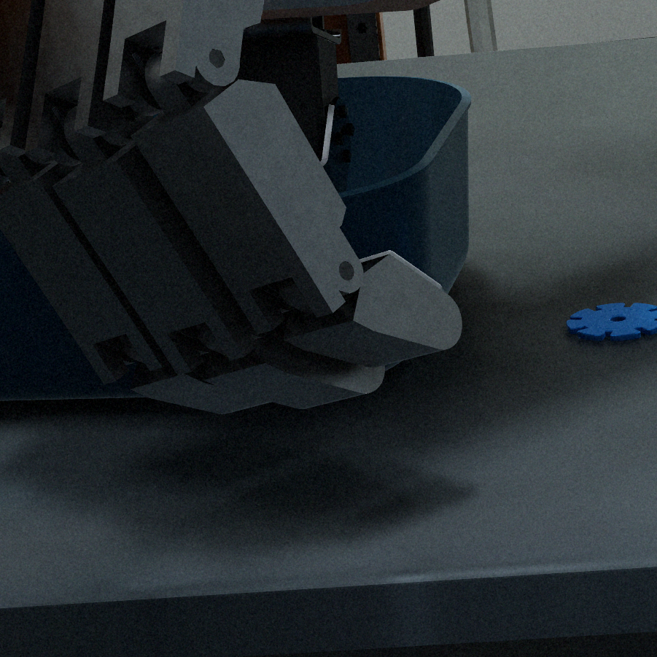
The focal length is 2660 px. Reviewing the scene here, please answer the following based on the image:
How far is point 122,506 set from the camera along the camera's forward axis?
0.725 metres

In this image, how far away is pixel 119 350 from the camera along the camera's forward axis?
2.447 ft

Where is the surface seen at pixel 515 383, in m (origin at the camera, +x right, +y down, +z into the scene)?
(0.055, 0.016, 0.787)

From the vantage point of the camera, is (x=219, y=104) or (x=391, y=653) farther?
(x=391, y=653)

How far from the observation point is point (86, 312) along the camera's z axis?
73.4cm

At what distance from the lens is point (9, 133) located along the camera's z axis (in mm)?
710

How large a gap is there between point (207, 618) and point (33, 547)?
0.063 m

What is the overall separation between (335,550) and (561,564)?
0.060m

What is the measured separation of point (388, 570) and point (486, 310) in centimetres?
20.6

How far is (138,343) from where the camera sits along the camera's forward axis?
0.725 m

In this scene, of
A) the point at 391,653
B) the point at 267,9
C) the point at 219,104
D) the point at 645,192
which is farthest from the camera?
the point at 645,192

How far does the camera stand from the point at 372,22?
1.502m

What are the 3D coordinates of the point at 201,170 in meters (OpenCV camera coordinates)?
(-0.032, -0.040, 0.669)

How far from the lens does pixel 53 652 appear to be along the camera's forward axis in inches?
26.38

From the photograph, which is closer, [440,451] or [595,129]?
[440,451]

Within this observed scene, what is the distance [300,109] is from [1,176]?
0.132 m

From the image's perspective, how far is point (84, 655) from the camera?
669mm

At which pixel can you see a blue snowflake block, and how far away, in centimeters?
(615,325), 82.0 centimeters
